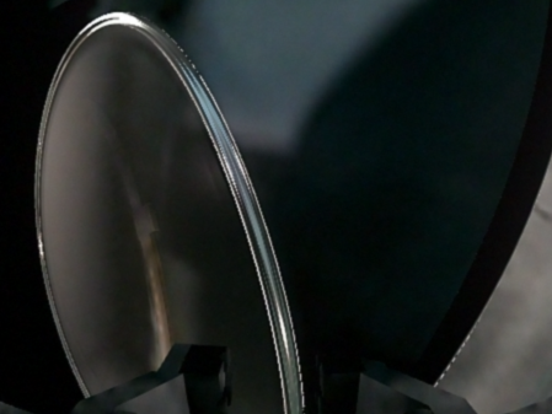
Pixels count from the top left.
The side of the gripper that the point at (51, 376) is on is the left.
Moving straight along its axis, the tool tip reaches the level of the point at (51, 376) after 213 millimetres.
In the eye-in-hand camera, the up/down gap between the gripper's aim and the point at (51, 376) is 190 millimetres down.
